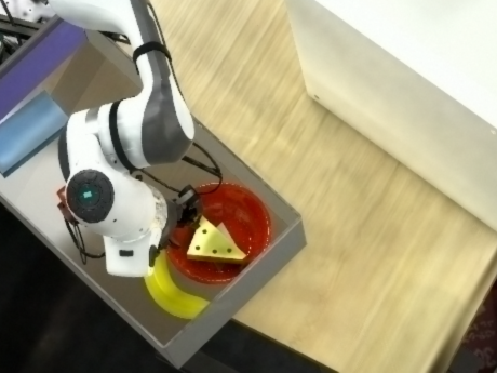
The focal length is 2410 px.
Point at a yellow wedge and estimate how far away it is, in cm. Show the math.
Location: (211, 248)
Edge pixels: (193, 237), (247, 258)
Span in pixels = sqrt((247 - 193)^2 + (258 - 237)^2) = 58 px
Real span: about 8.7 cm
Distance from the camera = focal length * real span / span in pixels = 2410 * 8.7 / 58 = 361.5 cm
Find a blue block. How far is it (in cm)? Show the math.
Location: (40, 118)
Edge pixels: (10, 116), (38, 151)
Span in pixels = sqrt((38 - 10)^2 + (151 - 116)^2) = 45 px
Real span: about 7.1 cm
Distance from the camera = focal length * real span / span in pixels = 2410 * 7.1 / 45 = 380.2 cm
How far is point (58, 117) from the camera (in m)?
3.667
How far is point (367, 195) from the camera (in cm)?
358.7
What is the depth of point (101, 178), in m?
3.175
